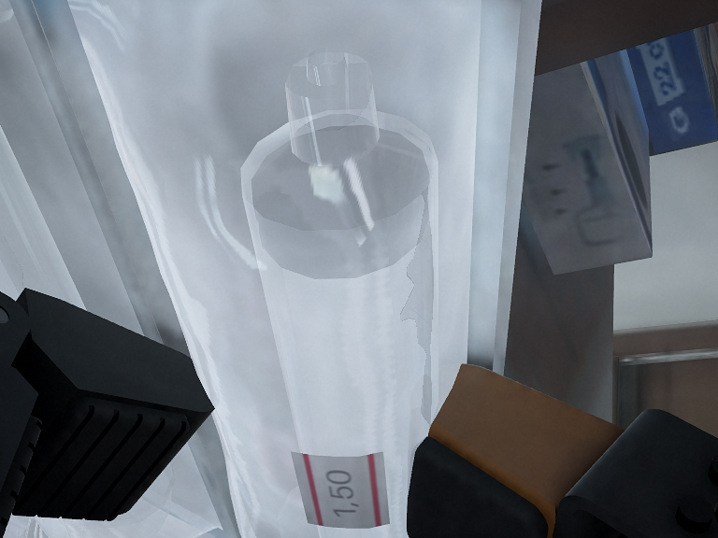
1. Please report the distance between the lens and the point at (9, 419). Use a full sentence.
Along the camera's viewing axis, the point at (9, 419) is 8.8 cm out.
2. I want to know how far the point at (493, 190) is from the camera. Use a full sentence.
In camera coordinates, the point at (493, 190) has a depth of 10.3 cm.
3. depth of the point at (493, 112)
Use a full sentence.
The camera sees the point at (493, 112) at a depth of 9.5 cm.
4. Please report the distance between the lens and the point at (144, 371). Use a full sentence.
The depth of the point at (144, 371) is 11.4 cm.
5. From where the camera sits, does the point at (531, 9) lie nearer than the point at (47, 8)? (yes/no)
no
